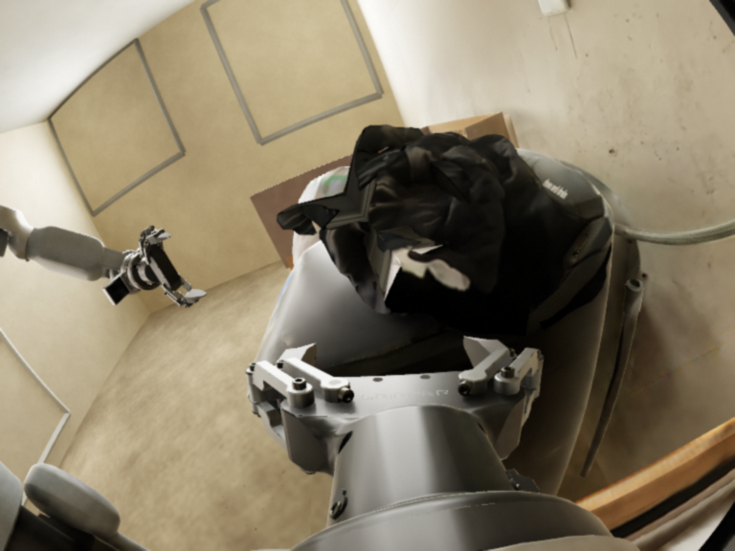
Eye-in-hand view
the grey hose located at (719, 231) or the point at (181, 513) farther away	point at (181, 513)
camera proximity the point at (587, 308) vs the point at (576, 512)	point at (576, 512)
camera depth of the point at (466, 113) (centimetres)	108.9
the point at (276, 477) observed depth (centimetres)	118.3
